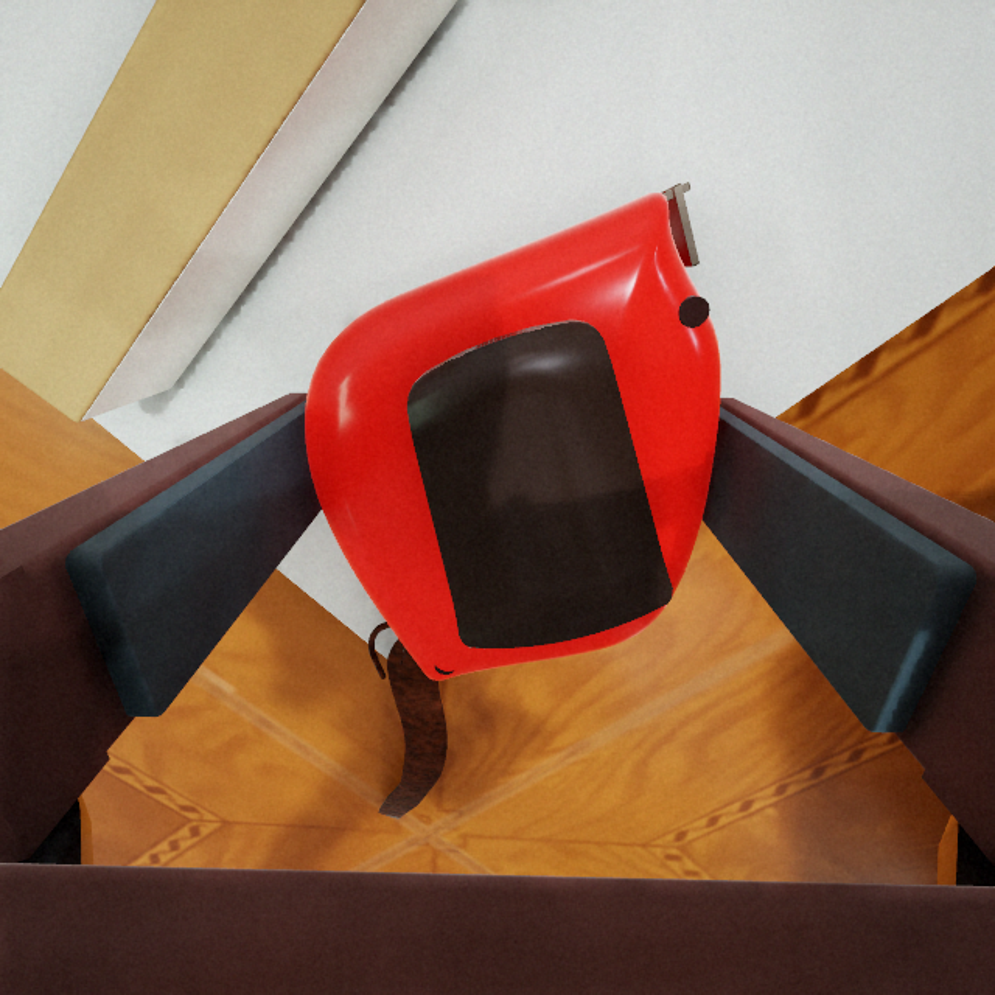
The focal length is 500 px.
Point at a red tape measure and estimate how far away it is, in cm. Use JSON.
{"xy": [571, 498], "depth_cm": 7.9}
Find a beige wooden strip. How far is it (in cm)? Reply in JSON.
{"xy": [160, 170], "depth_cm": 7.8}
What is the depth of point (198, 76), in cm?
7.3
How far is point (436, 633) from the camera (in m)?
0.096
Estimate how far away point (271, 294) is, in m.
0.113
